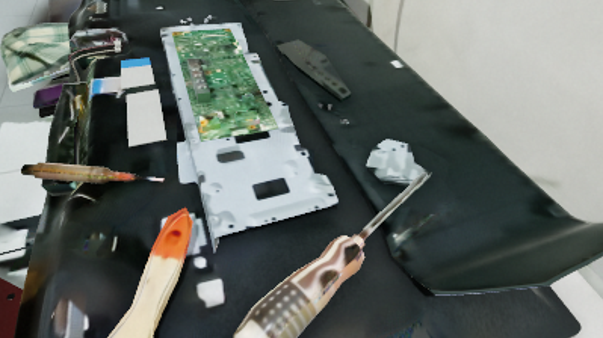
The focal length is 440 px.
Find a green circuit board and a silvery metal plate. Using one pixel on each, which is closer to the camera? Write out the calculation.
Green circuit board: pixel (216, 82), depth ~ 50.6 cm
Silvery metal plate: pixel (286, 177), depth ~ 39.9 cm
Compare the depths: 39.9 < 50.6
Closer to the camera: silvery metal plate
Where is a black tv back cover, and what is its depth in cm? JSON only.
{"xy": [516, 237], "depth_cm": 38.0}
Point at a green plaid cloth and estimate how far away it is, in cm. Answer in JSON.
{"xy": [34, 56], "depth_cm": 98.8}
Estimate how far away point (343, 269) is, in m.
0.313
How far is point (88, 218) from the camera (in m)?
0.349
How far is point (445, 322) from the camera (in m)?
0.333
